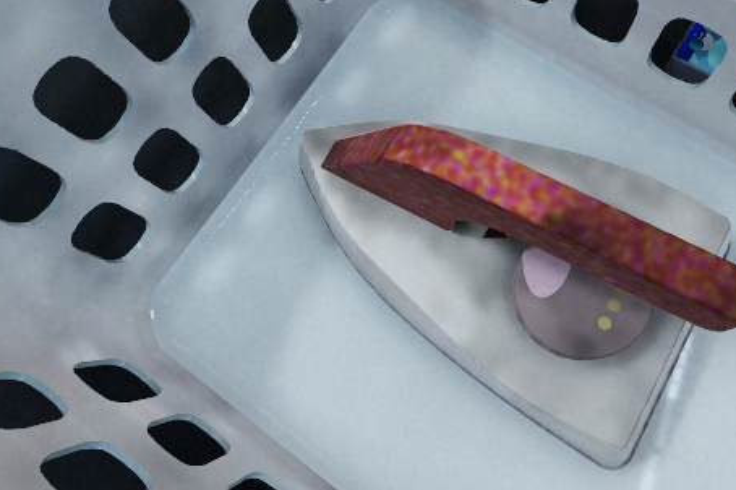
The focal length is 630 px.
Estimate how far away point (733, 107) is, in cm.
17.6
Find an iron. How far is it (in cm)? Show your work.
Position in the image: (412, 202)
Opposite edges: (354, 123), (679, 355)
Size in pixels = sqrt((679 - 354)^2 + (355 - 123)^2) = 399 px
True size ≈ 10.7 cm
Distance = focal length * true size / size in pixels = 630 * 10.7 / 399 = 16.9 cm
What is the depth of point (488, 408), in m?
0.183
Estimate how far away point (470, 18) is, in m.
0.214
